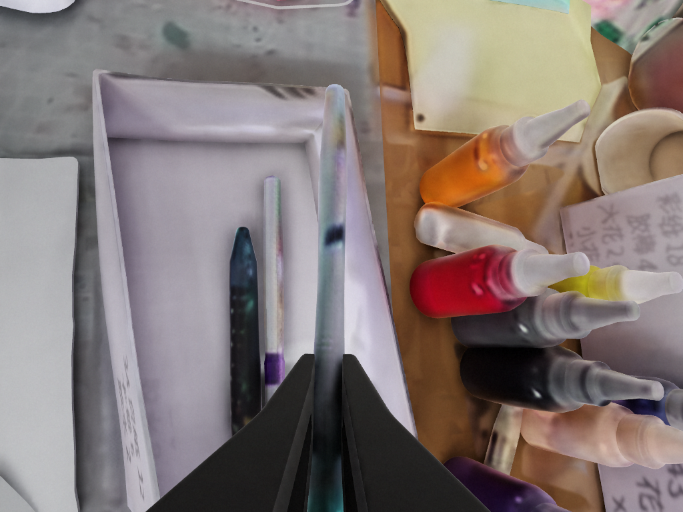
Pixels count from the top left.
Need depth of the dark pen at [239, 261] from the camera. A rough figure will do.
Around 21cm.

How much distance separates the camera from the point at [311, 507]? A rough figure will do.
It's roughly 11cm from the lens.

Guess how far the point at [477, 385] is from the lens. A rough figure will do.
25cm.

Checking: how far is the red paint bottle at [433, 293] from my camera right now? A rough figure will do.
Around 24cm.

